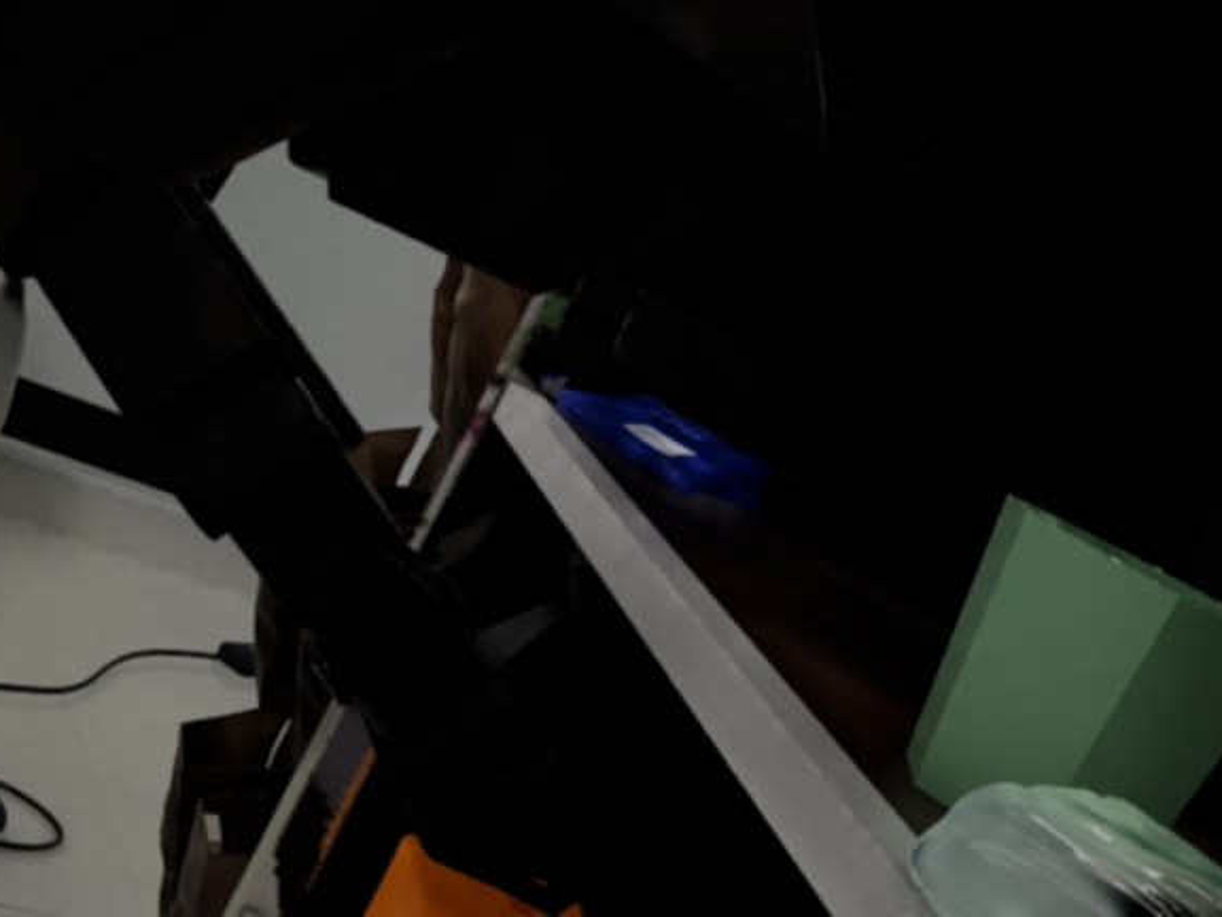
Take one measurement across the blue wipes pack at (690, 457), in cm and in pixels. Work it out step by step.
True span: about 10.4 cm
Edge pixels: (575, 390), (756, 496)
Apparent span = sqrt((756 - 575)^2 + (496 - 390)^2) = 210 px
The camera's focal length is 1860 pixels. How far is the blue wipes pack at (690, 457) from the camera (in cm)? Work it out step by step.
Distance from the camera = focal length * true span / apparent span = 1860 * 10.4 / 210 = 92.1 cm
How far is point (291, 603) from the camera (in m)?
0.780
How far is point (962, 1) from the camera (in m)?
0.629
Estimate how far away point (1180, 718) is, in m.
0.476
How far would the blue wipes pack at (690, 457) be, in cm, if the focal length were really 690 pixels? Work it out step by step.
Distance from the camera = focal length * true span / apparent span = 690 * 10.4 / 210 = 34.2 cm
